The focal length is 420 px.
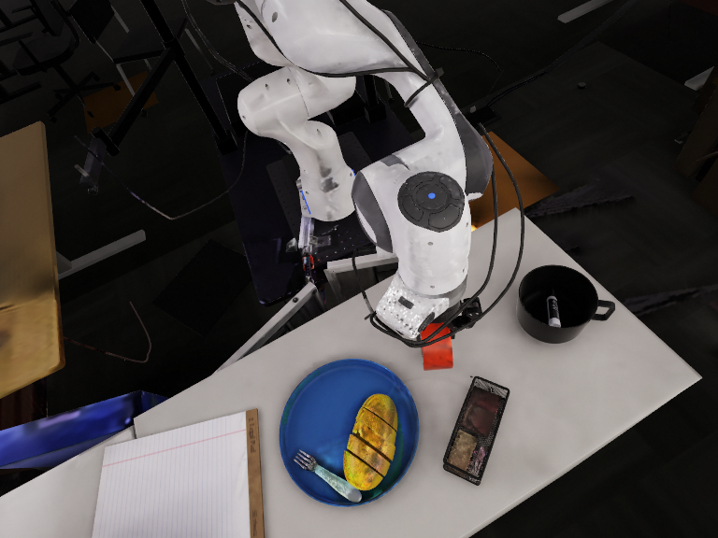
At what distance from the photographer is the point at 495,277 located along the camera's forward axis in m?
0.870

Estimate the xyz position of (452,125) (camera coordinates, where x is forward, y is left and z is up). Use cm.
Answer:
(51.8, -11.5, 17.5)

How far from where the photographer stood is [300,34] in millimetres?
476

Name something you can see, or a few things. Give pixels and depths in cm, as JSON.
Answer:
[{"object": "black mug", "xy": [581, 310], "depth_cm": 78.1}, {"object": "black wire mesh holder", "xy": [491, 389], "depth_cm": 72.1}, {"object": "tan block", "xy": [467, 443], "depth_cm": 70.4}, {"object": "blue plate", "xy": [325, 389], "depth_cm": 79.9}, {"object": "yellow bread-like food", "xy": [377, 414], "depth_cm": 72.3}]

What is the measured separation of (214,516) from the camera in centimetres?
71.0

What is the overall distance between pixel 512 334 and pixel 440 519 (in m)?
0.341

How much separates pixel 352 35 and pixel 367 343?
54.6 centimetres

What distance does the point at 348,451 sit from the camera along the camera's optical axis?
2.356 ft

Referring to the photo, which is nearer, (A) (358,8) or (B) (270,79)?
(A) (358,8)

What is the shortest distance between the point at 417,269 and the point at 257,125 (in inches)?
21.64

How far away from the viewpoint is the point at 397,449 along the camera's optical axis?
71.7 centimetres

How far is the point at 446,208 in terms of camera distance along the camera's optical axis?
0.426 m

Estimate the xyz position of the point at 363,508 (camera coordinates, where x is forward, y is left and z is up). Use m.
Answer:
(0.682, -0.007, -0.385)

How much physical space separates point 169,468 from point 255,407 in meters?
0.179

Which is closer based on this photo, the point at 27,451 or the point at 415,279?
the point at 415,279

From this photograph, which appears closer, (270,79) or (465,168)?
(465,168)

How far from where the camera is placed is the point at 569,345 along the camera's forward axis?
2.519ft

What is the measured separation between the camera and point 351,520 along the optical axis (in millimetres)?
676
